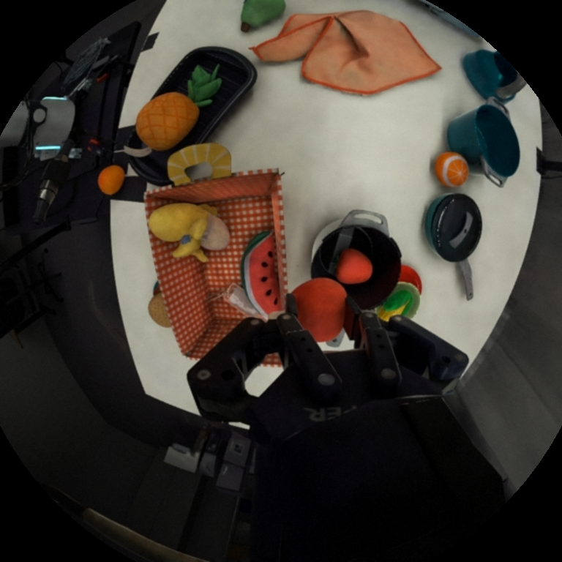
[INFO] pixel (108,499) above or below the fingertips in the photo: below
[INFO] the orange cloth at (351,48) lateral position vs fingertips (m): 0.08 right
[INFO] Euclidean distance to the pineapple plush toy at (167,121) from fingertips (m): 0.30
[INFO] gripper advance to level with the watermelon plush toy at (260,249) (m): 0.13
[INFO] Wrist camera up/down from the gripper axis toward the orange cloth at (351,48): up
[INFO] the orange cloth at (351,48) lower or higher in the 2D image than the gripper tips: higher
